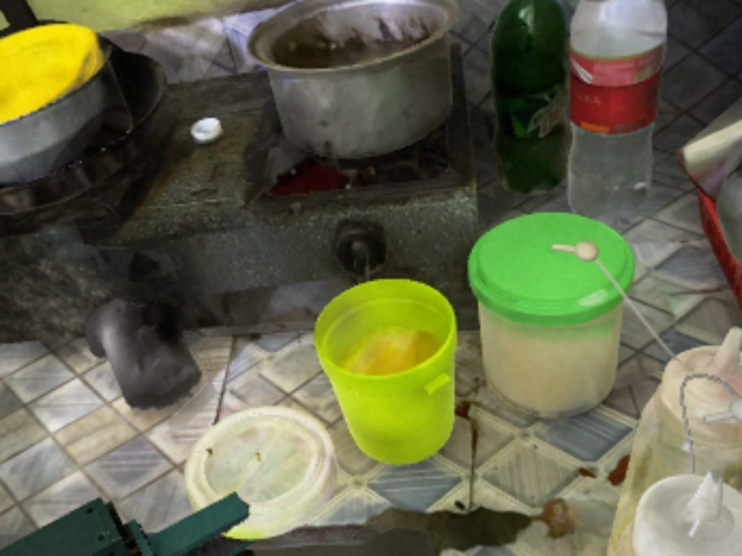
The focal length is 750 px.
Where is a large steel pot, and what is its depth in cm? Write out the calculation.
Position in the image: (359, 80)
Edges: (272, 87), (450, 51)
Size in pixels = √((450 - 272)² + (87 - 51)²) = 182 px
Actual size ≈ 17.6 cm
Depth = focal length · actual size / size in pixels = 750 · 17.6 / 182 = 72.5 cm
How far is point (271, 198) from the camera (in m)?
0.750
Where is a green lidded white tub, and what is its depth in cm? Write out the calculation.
Position in the image: (524, 357)
Edges: (483, 358), (617, 358)
Size in pixels = 617 - 483 = 134 px
Actual size ≈ 11.9 cm
Depth = focal length · actual size / size in pixels = 750 · 11.9 / 134 = 66.6 cm
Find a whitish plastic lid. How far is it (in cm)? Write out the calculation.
Position in the image: (301, 473)
Edges: (188, 496), (334, 448)
Size in pixels = √((334 - 188)² + (496 - 448)²) = 154 px
Actual size ≈ 12.4 cm
Depth = focal length · actual size / size in pixels = 750 · 12.4 / 154 = 60.4 cm
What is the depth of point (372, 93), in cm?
70.0
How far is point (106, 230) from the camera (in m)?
0.776
